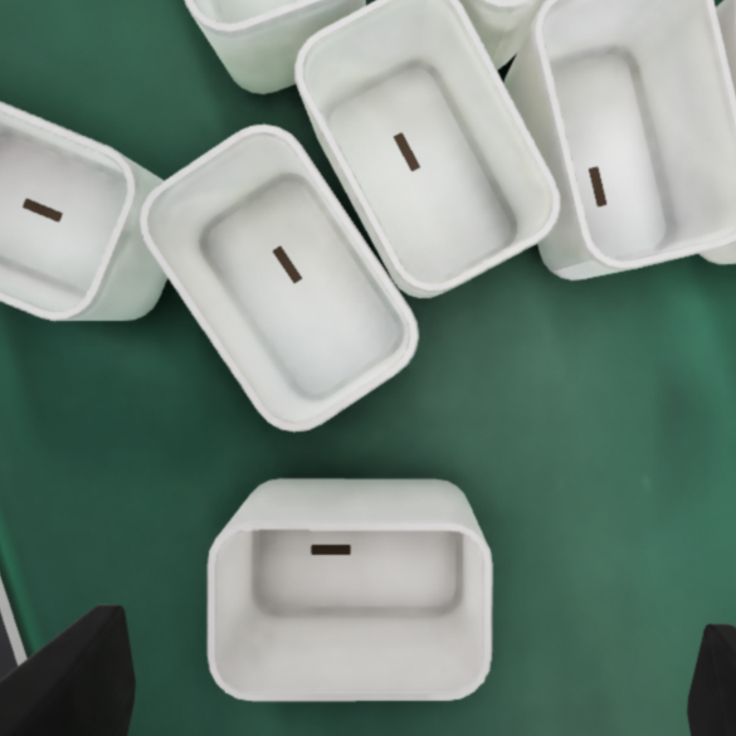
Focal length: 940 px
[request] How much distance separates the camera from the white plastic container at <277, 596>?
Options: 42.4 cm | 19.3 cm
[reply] 19.3 cm
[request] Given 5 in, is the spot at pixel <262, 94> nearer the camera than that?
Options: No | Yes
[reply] No
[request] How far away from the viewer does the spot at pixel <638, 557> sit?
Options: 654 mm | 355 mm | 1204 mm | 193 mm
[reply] 193 mm
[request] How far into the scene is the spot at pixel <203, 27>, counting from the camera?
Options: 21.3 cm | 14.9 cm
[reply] 14.9 cm
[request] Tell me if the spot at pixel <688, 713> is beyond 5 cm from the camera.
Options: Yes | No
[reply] Yes
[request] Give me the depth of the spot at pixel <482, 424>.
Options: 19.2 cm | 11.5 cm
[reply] 19.2 cm
